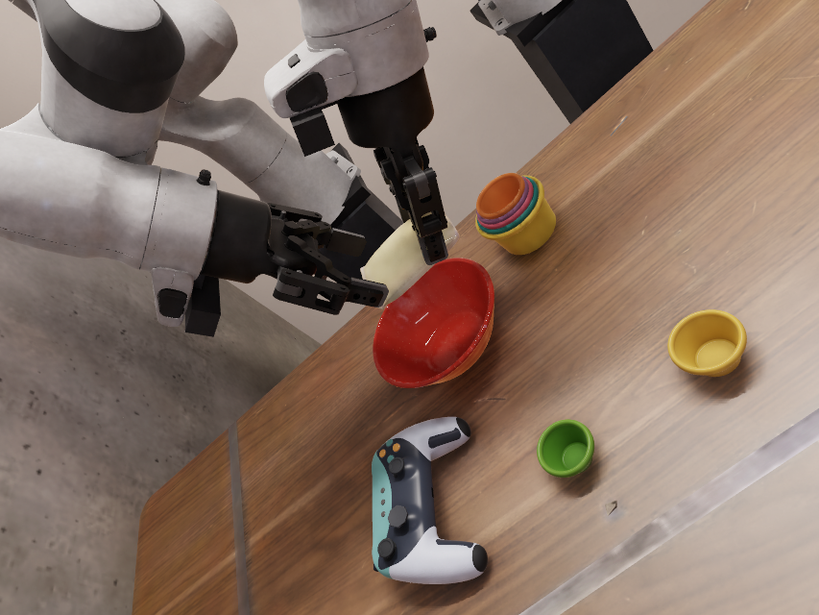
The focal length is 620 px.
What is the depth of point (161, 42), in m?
0.460
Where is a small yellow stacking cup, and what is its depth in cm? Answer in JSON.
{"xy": [710, 341], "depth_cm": 50.6}
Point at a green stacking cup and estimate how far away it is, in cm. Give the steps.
Location: (566, 438)
Edge pixels: (536, 448), (594, 448)
Size in the image = 594 - 536 = 58 px
Physical size ~ 5.0 cm
Depth = focal length * physical size / size in the image = 620 * 5.0 / 58 = 53.4 cm
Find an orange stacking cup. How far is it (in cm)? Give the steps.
Location: (495, 205)
Edge pixels: (480, 216), (520, 175)
Size in the image = sqrt((520 - 480)**2 + (216 - 175)**2) = 57 px
Physical size ~ 6.1 cm
Depth = focal length * physical size / size in the image = 620 * 6.1 / 57 = 66.4 cm
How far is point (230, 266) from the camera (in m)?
0.520
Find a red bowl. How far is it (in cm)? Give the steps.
Location: (418, 353)
Edge pixels: (381, 376), (492, 281)
Size in the image = sqrt((492 - 381)**2 + (376 - 281)**2) = 146 px
Physical size ~ 15.9 cm
Depth = focal length * physical size / size in the image = 620 * 15.9 / 146 = 67.5 cm
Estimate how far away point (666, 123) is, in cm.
66.8
